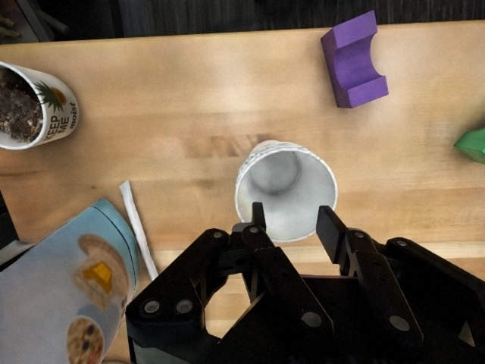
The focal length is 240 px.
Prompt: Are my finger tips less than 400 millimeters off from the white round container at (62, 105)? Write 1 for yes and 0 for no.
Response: 1

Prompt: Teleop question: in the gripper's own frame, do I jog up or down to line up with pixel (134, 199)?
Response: down

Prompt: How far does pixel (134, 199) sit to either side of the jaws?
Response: 177 millimeters to the left

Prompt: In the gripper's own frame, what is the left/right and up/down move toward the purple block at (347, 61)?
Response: 71 millimeters to the right, 116 millimeters up

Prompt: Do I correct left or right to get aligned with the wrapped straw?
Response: left

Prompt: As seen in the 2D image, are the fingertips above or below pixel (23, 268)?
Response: above

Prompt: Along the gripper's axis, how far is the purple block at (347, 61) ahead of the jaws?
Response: 113 millimeters

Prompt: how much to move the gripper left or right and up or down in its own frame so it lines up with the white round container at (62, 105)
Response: 222 millimeters to the left, 74 millimeters up

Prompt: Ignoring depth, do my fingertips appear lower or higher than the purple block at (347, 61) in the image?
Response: lower

